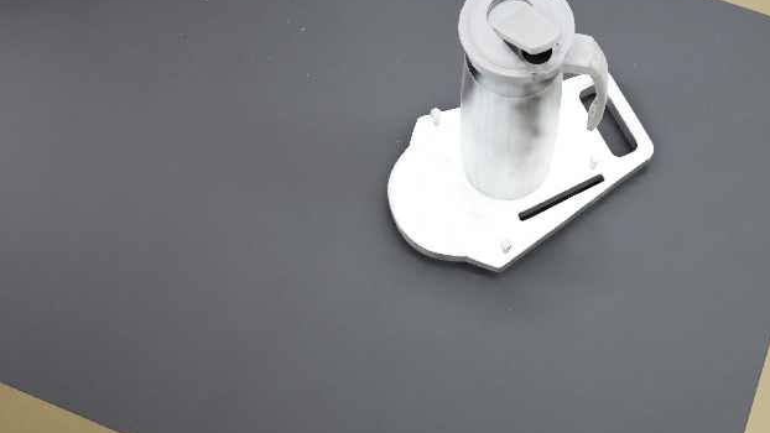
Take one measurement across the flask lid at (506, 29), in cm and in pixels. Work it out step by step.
Physical span ≈ 8.7 cm
Endpoints: (458, 29), (574, 29)
Span in the image = 574 - 458 = 116 px
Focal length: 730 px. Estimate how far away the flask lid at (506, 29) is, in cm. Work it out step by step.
Distance from the camera = focal length * physical span / span in the image = 730 * 8.7 / 116 = 54.7 cm
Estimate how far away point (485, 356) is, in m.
0.737
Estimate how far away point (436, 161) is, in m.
0.773
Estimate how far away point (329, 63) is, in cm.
82.9
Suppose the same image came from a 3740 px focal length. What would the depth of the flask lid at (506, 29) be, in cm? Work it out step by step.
Distance from the camera = focal length * physical span / span in the image = 3740 * 8.7 / 116 = 280.5 cm
